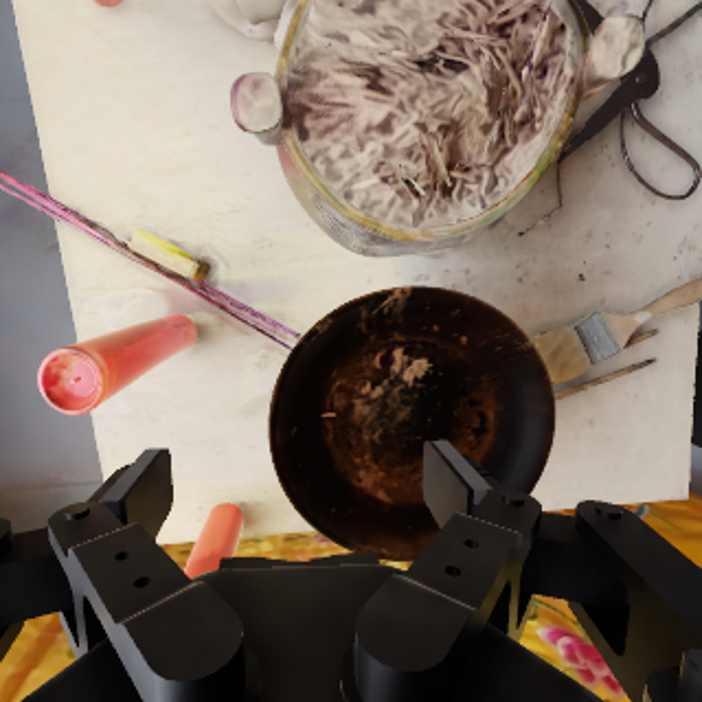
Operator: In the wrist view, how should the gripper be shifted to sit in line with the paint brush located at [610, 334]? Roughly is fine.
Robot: 29 cm to the right / 1 cm up
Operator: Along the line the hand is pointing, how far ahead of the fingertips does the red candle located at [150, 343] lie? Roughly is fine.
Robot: 16 cm
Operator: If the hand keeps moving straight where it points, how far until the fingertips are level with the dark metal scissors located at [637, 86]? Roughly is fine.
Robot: 25 cm
